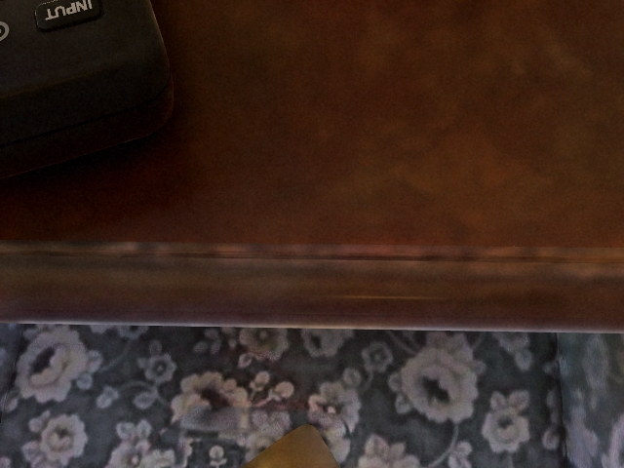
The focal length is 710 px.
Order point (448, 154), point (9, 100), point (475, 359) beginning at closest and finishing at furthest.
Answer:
point (9, 100) < point (448, 154) < point (475, 359)

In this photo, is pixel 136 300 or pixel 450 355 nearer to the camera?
pixel 136 300

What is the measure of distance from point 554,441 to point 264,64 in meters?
0.124

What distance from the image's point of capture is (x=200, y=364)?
194 mm

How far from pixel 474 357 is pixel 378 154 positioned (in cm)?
9.4

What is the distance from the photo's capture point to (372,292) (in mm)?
113

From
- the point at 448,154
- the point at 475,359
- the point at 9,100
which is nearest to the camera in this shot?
the point at 9,100

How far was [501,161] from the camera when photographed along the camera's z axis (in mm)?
118

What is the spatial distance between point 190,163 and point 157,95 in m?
0.016

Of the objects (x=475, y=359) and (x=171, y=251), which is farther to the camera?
(x=475, y=359)

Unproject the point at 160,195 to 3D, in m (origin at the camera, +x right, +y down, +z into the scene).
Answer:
(-0.025, -0.006, 0.117)

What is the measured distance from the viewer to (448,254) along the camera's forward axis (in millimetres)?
111

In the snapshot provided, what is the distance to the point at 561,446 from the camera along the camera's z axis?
0.603 feet

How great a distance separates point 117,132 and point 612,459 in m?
0.123

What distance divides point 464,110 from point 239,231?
0.044 metres

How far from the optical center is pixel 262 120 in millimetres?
123

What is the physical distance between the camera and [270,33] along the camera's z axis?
0.131 metres

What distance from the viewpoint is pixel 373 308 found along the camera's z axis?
114mm

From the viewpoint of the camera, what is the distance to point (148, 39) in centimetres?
9.9

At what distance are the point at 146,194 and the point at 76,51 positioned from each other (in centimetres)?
2.7

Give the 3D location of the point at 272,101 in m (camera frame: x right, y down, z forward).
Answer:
(-0.007, -0.023, 0.124)

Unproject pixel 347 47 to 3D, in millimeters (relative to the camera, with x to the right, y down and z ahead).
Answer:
(7, -34, 129)

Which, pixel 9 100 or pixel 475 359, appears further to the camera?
pixel 475 359
